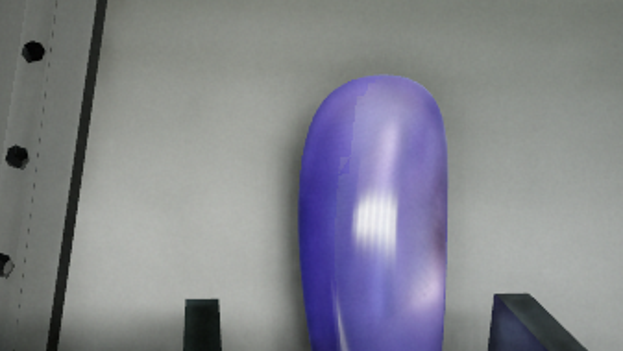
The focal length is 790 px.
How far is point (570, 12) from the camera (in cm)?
19.9
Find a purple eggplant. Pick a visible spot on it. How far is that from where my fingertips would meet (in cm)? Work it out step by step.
Where the fingertips would meet: at (352, 329), depth: about 17.1 cm
Purple eggplant: at (383, 207), depth: about 16.6 cm
Ahead = object depth - fingertip depth = 16.6 - 17.1 = -0.5 cm
Right of the fingertips: about 0.6 cm
Down from the fingertips: about -2.6 cm
Straight-line distance = sqrt(ahead^2 + right^2 + down^2) = sqrt((-0.5)^2 + 0.6^2 + (-2.6)^2) = 2.7 cm
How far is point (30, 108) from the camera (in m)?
0.185
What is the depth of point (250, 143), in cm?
19.6
